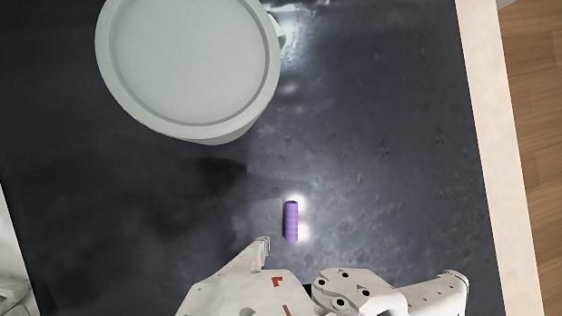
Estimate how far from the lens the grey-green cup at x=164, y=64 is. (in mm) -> Roughly 109 millimetres.
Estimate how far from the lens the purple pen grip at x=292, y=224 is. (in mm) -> Roughly 210 millimetres.
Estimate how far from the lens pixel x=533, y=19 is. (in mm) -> Roughly 1264 millimetres.
